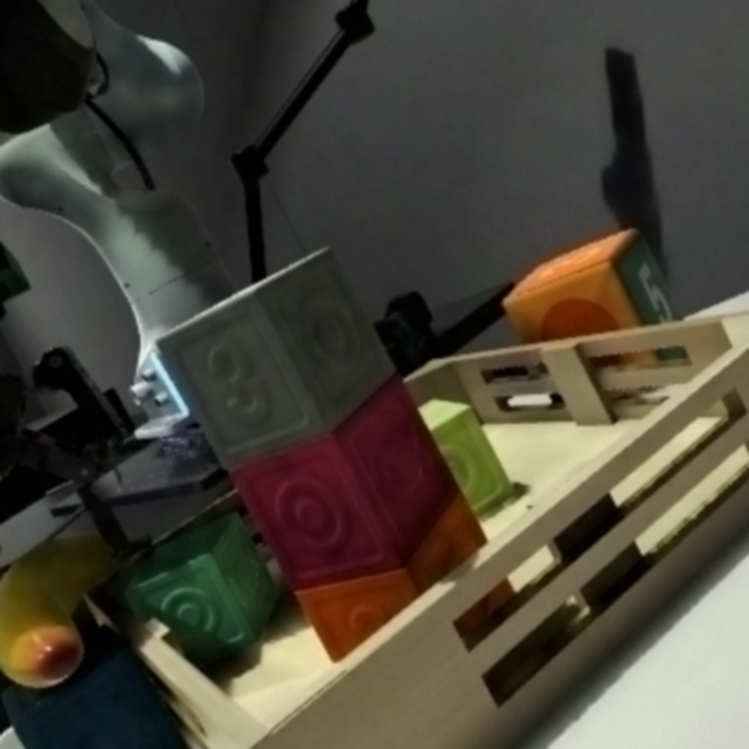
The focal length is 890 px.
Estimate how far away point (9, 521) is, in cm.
122.6
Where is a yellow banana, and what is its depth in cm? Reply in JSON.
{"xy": [22, 632], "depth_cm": 35.5}
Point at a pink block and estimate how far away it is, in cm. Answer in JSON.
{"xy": [326, 498], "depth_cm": 30.6}
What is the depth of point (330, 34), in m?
1.904
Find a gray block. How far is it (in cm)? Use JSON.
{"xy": [301, 345], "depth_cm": 30.2}
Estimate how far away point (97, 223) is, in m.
0.926
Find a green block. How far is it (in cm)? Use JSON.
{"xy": [217, 603], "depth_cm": 44.3}
